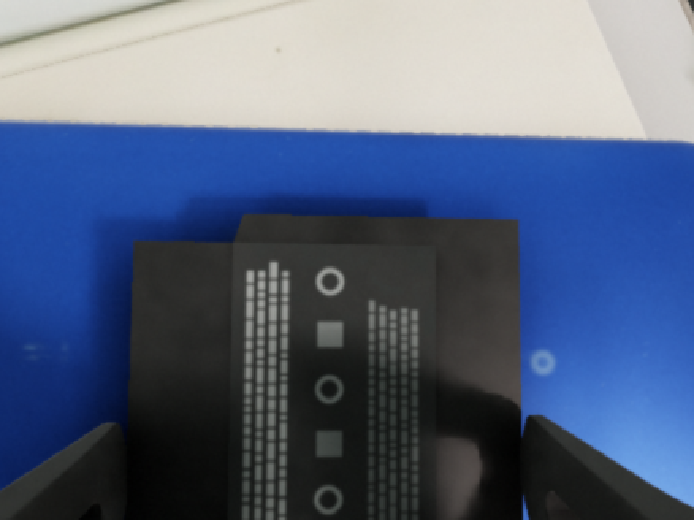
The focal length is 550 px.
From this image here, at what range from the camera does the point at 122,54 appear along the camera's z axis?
0.550 feet

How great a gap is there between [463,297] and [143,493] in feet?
0.248

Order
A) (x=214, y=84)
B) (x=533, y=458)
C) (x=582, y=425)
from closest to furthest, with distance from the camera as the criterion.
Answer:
(x=533, y=458) < (x=582, y=425) < (x=214, y=84)

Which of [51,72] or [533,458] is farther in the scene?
[51,72]

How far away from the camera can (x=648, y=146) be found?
153 mm

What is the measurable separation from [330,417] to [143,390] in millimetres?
38

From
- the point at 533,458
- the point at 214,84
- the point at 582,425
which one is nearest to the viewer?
the point at 533,458

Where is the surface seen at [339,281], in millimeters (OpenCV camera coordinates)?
(-1, 5, 113)

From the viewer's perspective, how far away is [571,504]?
0.086 metres

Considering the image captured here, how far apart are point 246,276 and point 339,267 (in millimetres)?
19

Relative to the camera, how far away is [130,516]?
10.4cm

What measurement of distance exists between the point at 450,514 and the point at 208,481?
0.162 feet

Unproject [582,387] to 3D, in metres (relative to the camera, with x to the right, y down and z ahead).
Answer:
(0.060, 0.033, 0.136)

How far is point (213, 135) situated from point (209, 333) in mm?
60

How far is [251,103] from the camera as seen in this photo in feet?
0.537

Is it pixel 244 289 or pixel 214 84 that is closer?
pixel 244 289

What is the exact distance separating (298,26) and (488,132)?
0.065m

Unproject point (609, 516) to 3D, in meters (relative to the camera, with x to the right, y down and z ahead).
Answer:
(0.038, 0.037, 0.075)

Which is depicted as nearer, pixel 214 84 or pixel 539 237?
pixel 539 237

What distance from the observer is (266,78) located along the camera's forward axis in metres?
0.166

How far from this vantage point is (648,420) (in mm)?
135

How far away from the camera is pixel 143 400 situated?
108 mm

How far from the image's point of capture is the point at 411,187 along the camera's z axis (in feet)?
0.474
